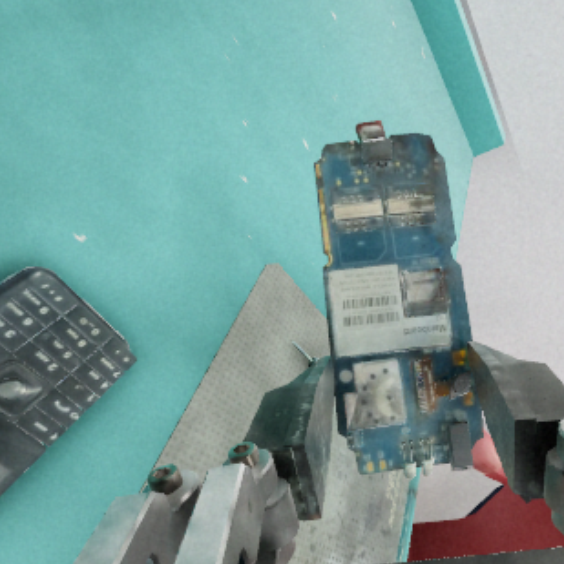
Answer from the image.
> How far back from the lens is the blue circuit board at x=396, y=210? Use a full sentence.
Along the camera's viewing axis, the blue circuit board at x=396, y=210 is 14.7cm out.
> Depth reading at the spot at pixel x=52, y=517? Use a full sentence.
The estimated depth of the spot at pixel x=52, y=517 from the camera is 19.1cm.
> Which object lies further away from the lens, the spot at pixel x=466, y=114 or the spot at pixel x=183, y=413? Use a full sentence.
Of the spot at pixel x=466, y=114 and the spot at pixel x=183, y=413, the more remote from the camera is the spot at pixel x=466, y=114.
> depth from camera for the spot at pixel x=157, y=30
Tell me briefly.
The spot at pixel x=157, y=30 is at a depth of 31.9cm.
